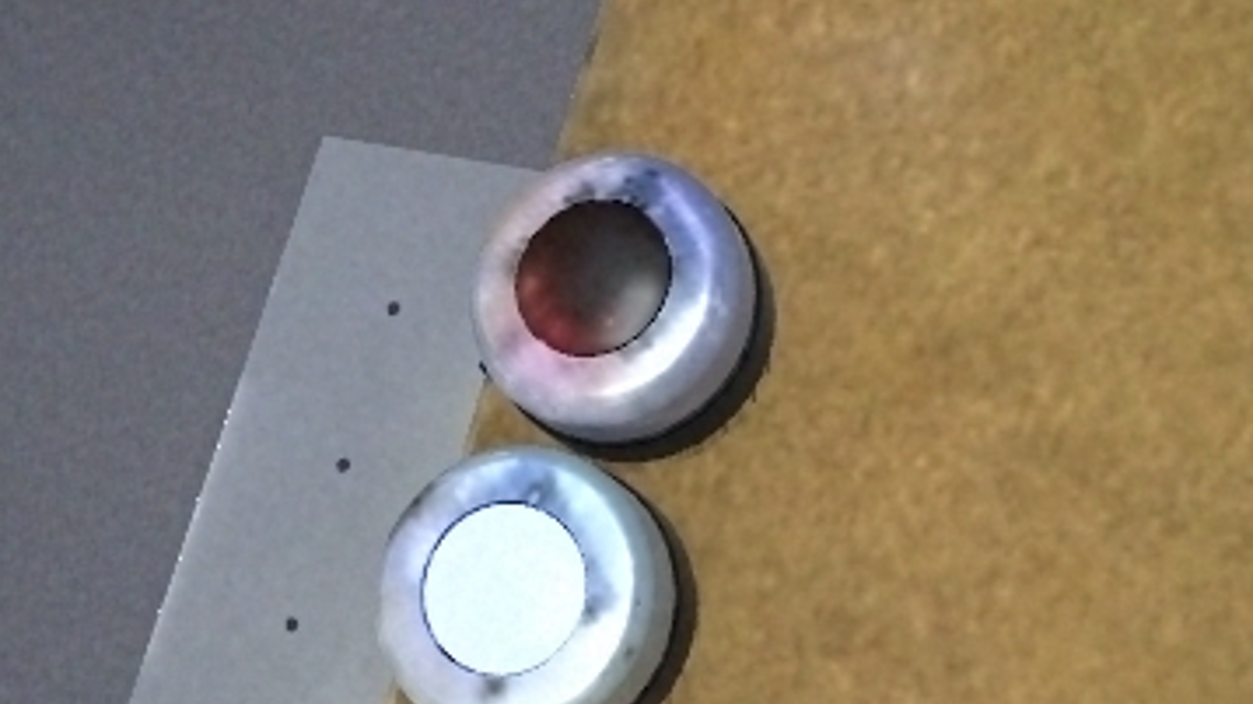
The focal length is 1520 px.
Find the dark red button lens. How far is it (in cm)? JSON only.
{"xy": [579, 288], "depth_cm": 35.2}
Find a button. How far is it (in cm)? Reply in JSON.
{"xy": [715, 299], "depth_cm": 34.6}
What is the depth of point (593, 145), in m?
0.403
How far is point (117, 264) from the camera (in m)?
1.970
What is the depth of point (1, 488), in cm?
195.9
